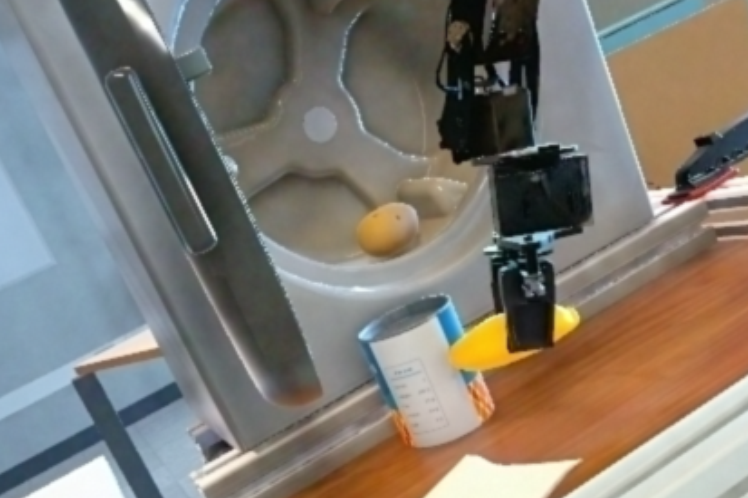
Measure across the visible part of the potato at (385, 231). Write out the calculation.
Real span ≈ 5.4 cm
Opposite edges: (360, 248), (416, 211)
Apparent span = √((416 − 360)² + (248 − 211)²) = 67 px
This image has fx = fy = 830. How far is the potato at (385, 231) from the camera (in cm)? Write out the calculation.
Depth = focal length × real span ÷ apparent span = 830 × 5.4 ÷ 67 = 66.9 cm
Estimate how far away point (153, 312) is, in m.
0.60
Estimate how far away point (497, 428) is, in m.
0.52
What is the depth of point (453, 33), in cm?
43.9
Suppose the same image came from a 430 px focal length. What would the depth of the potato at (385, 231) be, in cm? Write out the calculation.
Depth = focal length × real span ÷ apparent span = 430 × 5.4 ÷ 67 = 34.7 cm
